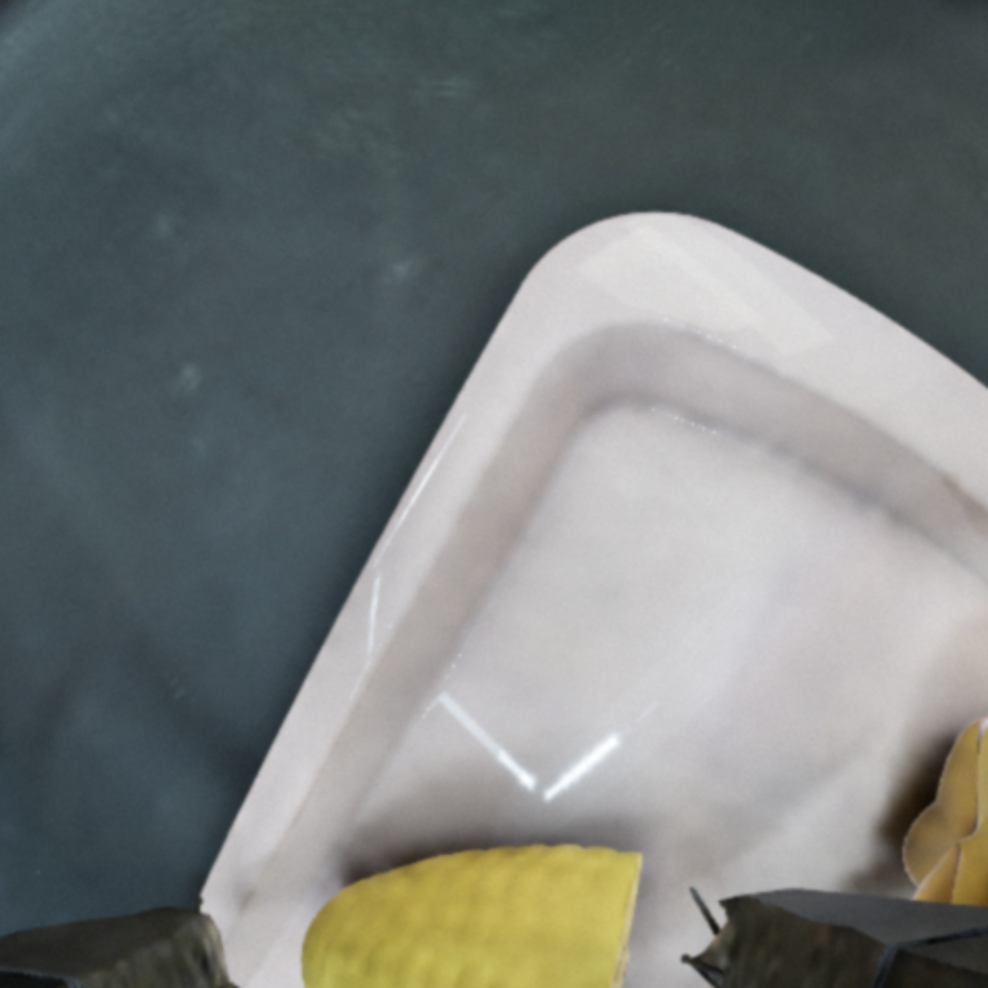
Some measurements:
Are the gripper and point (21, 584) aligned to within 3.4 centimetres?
Nope
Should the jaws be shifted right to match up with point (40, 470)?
Nope
